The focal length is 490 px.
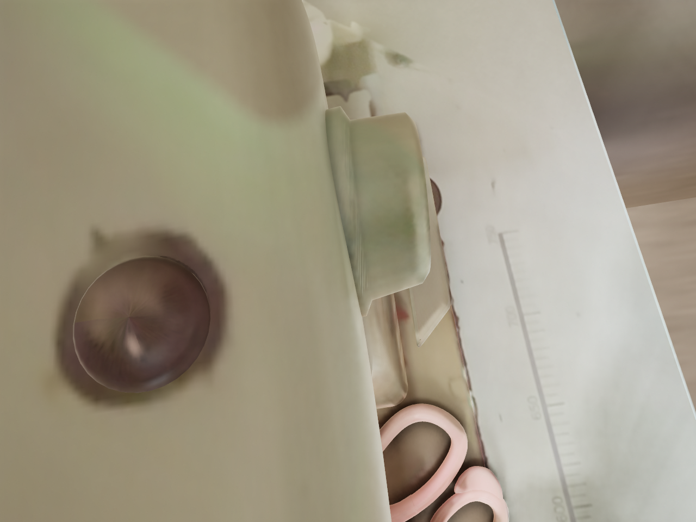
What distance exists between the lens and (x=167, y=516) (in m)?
0.068

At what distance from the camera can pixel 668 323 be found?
3.397 ft

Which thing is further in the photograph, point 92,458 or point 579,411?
point 579,411

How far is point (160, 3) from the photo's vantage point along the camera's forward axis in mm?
98

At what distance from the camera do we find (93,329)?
0.073 m

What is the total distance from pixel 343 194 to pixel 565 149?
9.61 inches

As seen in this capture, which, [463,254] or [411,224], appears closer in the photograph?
[411,224]

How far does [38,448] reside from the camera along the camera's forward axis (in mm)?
72

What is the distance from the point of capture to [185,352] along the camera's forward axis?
2.87 inches

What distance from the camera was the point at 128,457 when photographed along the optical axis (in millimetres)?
71

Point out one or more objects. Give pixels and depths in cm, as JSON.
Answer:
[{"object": "sewing machine dial", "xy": [373, 153], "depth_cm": 12.6}, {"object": "pink scissors", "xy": [443, 480], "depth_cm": 24.7}]

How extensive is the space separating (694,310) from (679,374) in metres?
0.948

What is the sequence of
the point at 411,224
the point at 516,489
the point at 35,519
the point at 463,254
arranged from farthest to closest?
the point at 463,254, the point at 516,489, the point at 411,224, the point at 35,519

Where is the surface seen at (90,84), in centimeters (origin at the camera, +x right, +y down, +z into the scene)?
(-4.8, -3.3, 9.3)

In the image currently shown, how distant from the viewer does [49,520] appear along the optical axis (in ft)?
0.226

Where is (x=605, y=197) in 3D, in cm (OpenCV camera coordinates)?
(15.7, -3.9, 30.1)

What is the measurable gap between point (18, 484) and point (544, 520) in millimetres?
254

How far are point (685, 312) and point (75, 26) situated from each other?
4.009ft
